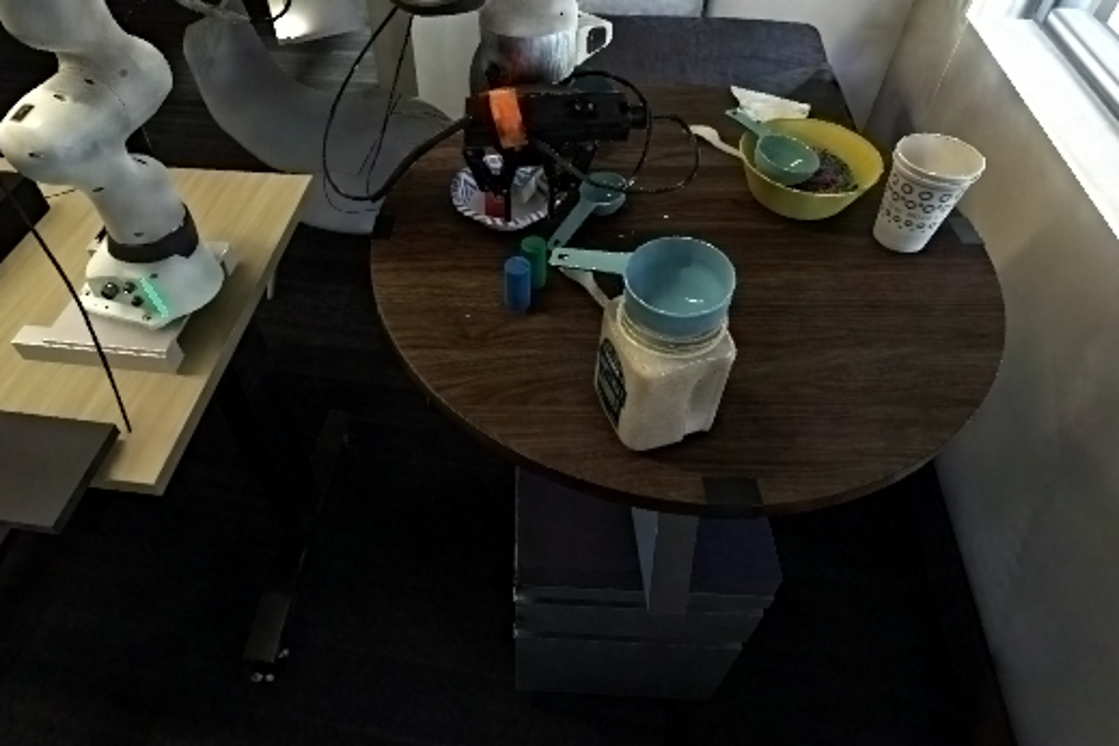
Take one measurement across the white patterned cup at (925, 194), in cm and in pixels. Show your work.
Physical span ≈ 8.0 cm
Opposite edges: (892, 167), (948, 212)
Apparent span = sqrt((948 - 892)^2 + (212 - 167)^2) = 72 px
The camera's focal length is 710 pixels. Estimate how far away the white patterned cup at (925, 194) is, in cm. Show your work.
Distance from the camera = focal length * physical span / apparent span = 710 * 8.0 / 72 = 78.9 cm
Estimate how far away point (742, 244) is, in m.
0.89
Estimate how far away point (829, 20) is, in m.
2.16
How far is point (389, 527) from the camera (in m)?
1.78
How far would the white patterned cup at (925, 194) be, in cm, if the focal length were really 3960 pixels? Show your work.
Distance from the camera = focal length * physical span / apparent span = 3960 * 8.0 / 72 = 440.0 cm
